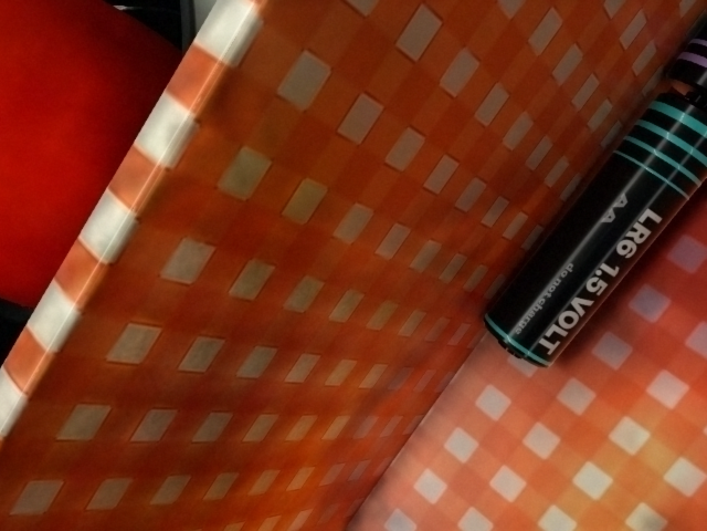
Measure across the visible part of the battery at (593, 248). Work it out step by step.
Physical size: about 4.9 cm
Edges: (511, 354), (703, 108)
Size in the image = sqrt((703 - 511)^2 + (354 - 108)^2) = 312 px
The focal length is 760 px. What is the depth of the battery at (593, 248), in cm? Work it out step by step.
Distance from the camera = focal length * physical size / size in the image = 760 * 4.9 / 312 = 11.9 cm
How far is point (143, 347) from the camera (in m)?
0.080
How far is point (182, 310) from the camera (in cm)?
8.0
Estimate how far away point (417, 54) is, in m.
0.080
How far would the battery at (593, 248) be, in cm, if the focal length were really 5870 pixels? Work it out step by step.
Distance from the camera = focal length * physical size / size in the image = 5870 * 4.9 / 312 = 92.2 cm
